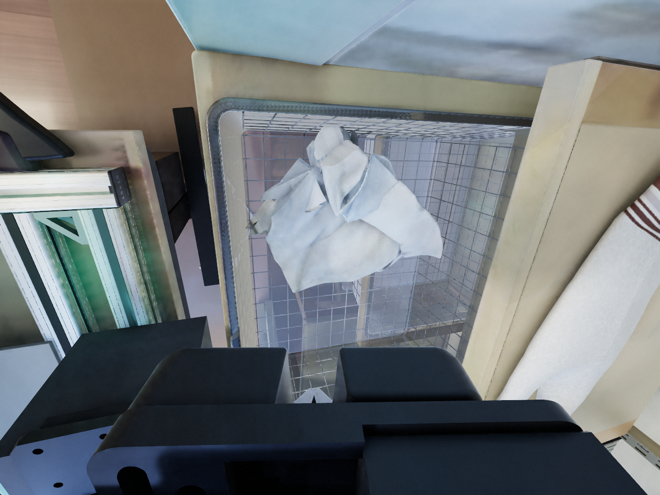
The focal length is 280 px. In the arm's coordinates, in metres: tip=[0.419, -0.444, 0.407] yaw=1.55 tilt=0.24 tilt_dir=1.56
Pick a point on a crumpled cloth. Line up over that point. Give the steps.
Crumpled cloth: pixel (310, 216)
Going straight down, the gripper lands at: (266, 215)
Offset right in the picture ≈ 0.066 m
Offset up in the picture ≈ -0.001 m
Picture right, in the arm's axes = (cos(yaw), sin(yaw)) = (cos(1.55), sin(1.55)) = (0.021, 1.000)
Picture up, in the arm's axes = (-sin(yaw), cos(yaw)) = (-1.000, 0.021)
Move = offset right · picture right + offset up · picture up = 0.066 · (0.021, 1.000) + (-0.001) · (-1.000, 0.021) = (0.002, 0.066) m
New position = tip + move = (0.419, -0.444) + (0.002, 0.066) = (0.421, -0.378) m
Length of the move = √(0.002² + 0.066²) = 0.066 m
Lined up already (within 0.02 m)? 0.066 ≥ 0.02, so no
